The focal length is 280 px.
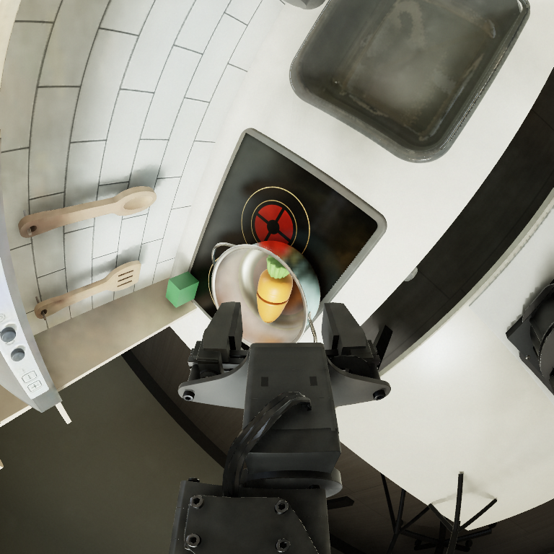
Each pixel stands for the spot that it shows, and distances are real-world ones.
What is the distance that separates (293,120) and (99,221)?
23.4cm

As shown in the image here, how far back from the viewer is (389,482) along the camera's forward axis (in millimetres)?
1066

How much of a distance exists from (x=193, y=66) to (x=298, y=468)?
30.8 centimetres

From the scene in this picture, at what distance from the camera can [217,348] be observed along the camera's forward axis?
0.416 ft

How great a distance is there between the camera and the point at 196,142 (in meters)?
0.29

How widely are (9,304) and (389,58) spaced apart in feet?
1.33

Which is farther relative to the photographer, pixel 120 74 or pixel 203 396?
pixel 120 74

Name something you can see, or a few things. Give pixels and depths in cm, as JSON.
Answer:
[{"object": "wooden slotted spatula", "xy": [123, 274], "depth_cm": 31.4}, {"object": "green block", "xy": [185, 291], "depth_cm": 39.1}, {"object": "orange toy carrot", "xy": [263, 306], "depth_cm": 30.0}, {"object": "wooden spoon", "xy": [122, 206], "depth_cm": 24.4}]

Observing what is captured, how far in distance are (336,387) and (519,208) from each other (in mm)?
787

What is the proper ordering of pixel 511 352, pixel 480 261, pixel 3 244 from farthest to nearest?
pixel 480 261 → pixel 511 352 → pixel 3 244

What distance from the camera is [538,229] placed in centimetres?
23.7

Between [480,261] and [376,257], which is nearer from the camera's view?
[376,257]

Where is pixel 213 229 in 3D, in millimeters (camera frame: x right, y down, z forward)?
(-85, -63, 358)

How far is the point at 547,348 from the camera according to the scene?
0.20m

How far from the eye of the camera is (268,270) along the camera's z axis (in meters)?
0.29

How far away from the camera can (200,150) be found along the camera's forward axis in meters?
0.31

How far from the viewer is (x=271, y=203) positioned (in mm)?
298

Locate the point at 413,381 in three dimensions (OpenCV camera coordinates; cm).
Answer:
(23.0, 17.5, 40.4)
